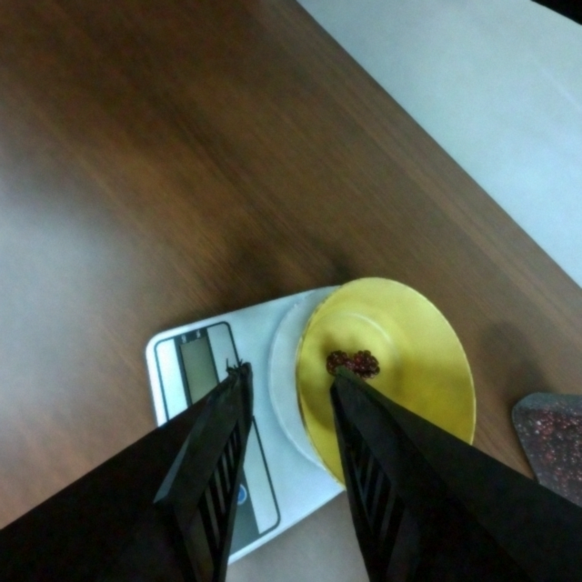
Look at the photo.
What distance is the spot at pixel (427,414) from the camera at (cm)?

13.0 centimetres

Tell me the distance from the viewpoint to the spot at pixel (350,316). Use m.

0.162 metres

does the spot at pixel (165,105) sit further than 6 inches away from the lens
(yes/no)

Yes

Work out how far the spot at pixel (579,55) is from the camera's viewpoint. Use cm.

23.7 centimetres

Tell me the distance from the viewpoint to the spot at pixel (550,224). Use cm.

33.8 centimetres

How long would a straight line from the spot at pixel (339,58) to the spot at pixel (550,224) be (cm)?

49.9 centimetres

